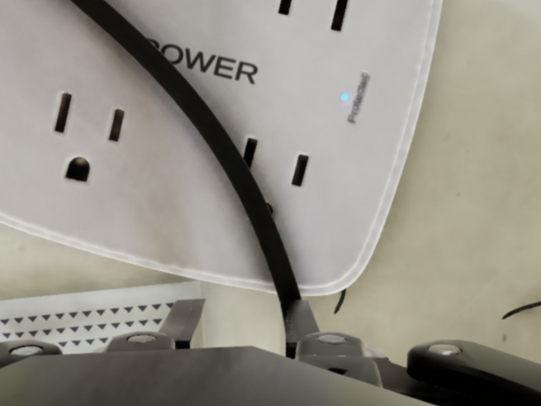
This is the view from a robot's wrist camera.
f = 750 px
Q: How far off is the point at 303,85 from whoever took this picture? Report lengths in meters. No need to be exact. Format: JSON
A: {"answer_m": 0.18}
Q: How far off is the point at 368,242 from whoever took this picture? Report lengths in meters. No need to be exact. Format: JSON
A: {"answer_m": 0.18}
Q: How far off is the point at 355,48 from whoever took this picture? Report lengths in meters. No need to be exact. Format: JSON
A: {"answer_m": 0.17}
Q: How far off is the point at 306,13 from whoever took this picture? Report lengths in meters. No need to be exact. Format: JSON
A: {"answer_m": 0.17}
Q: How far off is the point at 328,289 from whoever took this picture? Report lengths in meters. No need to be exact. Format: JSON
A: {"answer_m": 0.18}
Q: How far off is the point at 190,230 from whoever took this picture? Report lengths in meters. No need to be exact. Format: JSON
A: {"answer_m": 0.18}
